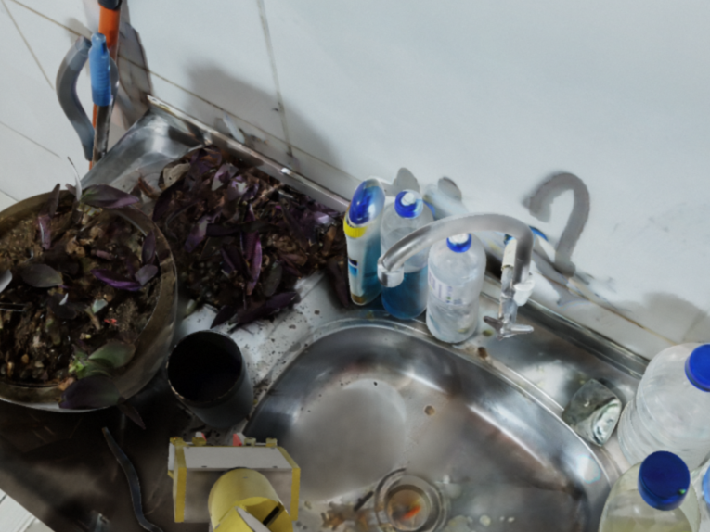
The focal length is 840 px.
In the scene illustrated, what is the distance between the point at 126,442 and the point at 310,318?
0.275 m

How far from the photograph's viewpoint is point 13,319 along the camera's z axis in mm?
966

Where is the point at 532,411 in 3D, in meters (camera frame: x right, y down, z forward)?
(0.224, 0.183, 1.056)

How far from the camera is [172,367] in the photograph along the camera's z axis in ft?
3.228

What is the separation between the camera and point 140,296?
3.174ft

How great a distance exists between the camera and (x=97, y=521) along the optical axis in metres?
0.987

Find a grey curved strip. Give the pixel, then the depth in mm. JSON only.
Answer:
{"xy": [72, 111], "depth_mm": 1163}

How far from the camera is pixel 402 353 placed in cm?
114.2

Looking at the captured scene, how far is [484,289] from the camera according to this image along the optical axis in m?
1.074

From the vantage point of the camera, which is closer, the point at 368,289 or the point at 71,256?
the point at 71,256

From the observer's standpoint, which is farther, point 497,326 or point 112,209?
point 112,209

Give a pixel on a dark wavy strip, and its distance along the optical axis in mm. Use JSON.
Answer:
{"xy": [126, 462], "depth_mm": 1008}

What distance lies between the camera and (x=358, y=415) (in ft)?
3.740

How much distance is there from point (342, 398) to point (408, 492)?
0.503ft

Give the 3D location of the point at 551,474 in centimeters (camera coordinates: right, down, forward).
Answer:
(25.6, 27.1, 108.8)

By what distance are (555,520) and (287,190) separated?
562mm

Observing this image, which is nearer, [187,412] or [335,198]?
[187,412]

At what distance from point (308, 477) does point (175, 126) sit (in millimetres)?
538

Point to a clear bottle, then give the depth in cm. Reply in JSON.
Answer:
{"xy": [455, 272], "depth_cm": 89.7}

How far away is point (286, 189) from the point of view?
3.815 feet
